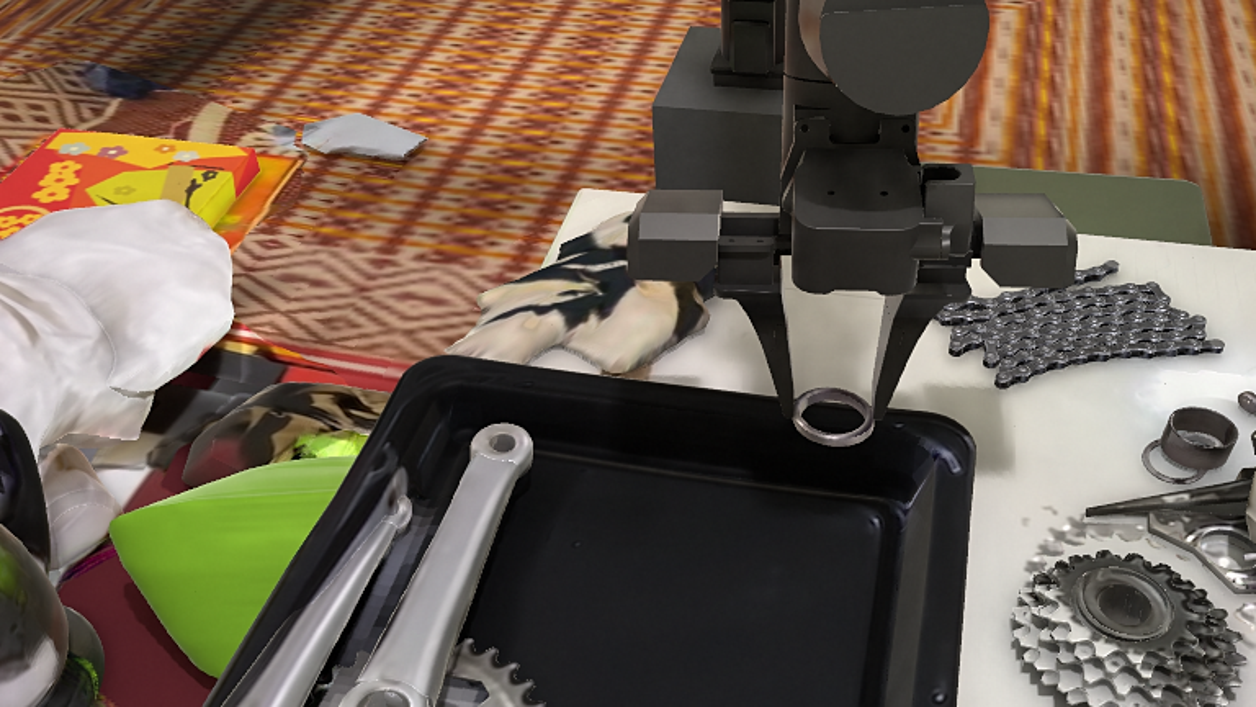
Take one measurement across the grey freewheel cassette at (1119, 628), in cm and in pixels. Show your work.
True size ~ 8.4 cm
Opposite edges: (1020, 628), (1226, 628)
Size in the image = 1226 - 1020 = 206 px
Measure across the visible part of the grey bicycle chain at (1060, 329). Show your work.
True size ~ 13.9 cm
Opposite edges: (948, 348), (1180, 310)
Size in the image = sqrt((1180 - 948)**2 + (348 - 310)**2) = 235 px
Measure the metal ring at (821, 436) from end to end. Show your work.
True size ~ 3.6 cm
Opposite edges: (793, 417), (872, 417)
Size in the image = 872 - 793 = 79 px
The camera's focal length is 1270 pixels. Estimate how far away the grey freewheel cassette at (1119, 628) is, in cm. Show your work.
Depth = focal length * true size / size in the image = 1270 * 8.4 / 206 = 51.8 cm
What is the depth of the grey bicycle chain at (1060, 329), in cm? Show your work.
Depth = focal length * true size / size in the image = 1270 * 13.9 / 235 = 75.1 cm
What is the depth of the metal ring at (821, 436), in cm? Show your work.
Depth = focal length * true size / size in the image = 1270 * 3.6 / 79 = 57.9 cm
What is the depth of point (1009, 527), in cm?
61.9
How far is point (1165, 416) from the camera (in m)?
0.674
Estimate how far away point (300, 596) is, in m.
0.569
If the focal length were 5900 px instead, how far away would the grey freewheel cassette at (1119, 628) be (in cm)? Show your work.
Depth = focal length * true size / size in the image = 5900 * 8.4 / 206 = 240.6 cm
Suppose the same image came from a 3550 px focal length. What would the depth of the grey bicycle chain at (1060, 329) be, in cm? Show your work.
Depth = focal length * true size / size in the image = 3550 * 13.9 / 235 = 210.0 cm
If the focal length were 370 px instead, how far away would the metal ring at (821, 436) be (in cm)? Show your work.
Depth = focal length * true size / size in the image = 370 * 3.6 / 79 = 16.9 cm
